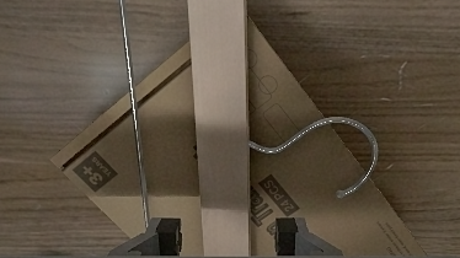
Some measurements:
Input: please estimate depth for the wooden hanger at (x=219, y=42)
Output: 203 mm
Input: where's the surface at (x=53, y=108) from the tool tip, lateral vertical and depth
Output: left 130 mm; up 38 mm; forward 104 mm
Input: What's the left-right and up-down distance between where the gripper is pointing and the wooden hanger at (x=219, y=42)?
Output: left 4 mm; up 91 mm
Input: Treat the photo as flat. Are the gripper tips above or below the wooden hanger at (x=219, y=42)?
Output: below
